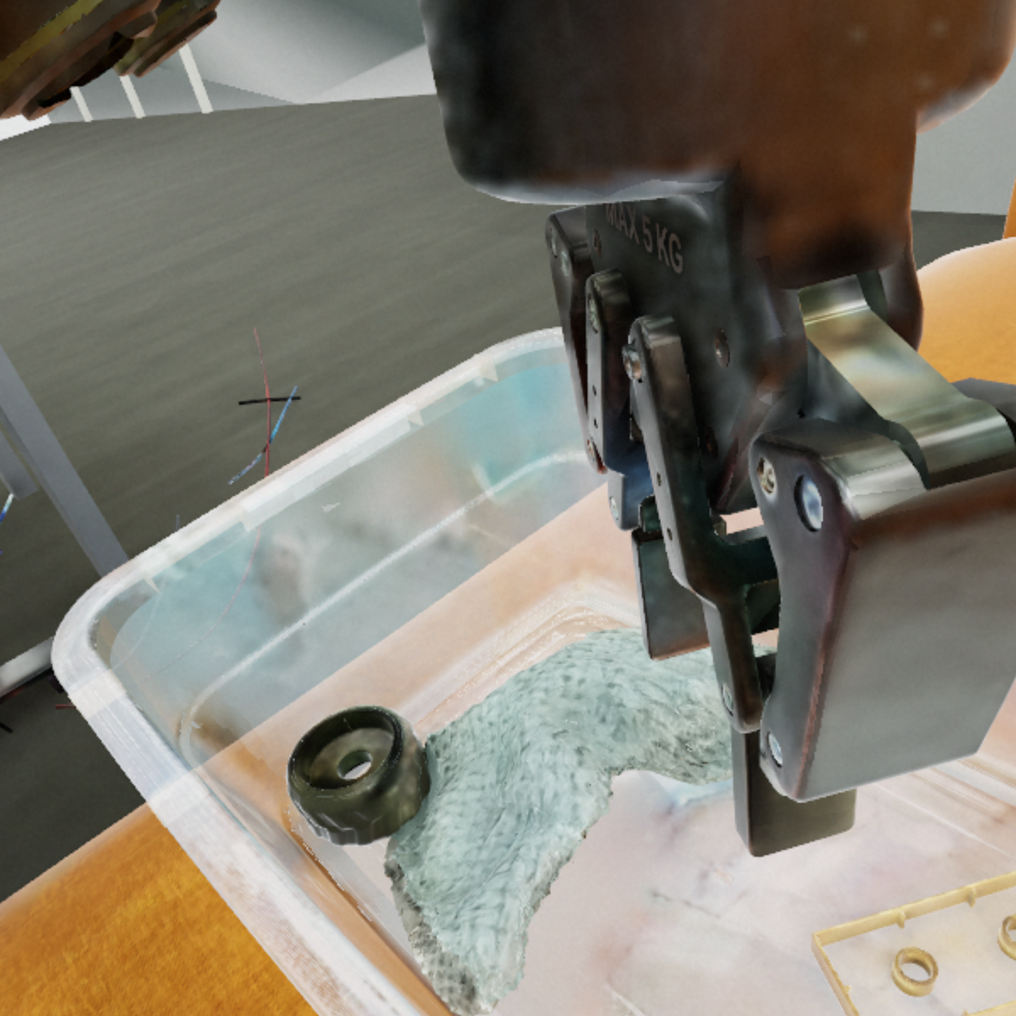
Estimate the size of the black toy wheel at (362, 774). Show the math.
Real size ≈ 5.7 cm
Edges: (296, 807), (422, 745)
Size in pixels = √((422 - 296)² + (807 - 745)²) = 140 px
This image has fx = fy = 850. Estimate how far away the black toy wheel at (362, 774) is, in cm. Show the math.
Distance = focal length · real size / size in pixels = 850 · 5.7 / 140 = 34.6 cm
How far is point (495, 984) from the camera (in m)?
0.253
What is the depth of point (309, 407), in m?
1.917
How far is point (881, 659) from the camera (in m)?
0.098
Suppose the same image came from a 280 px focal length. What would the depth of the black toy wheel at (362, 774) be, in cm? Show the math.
Distance = focal length · real size / size in pixels = 280 · 5.7 / 140 = 11.4 cm
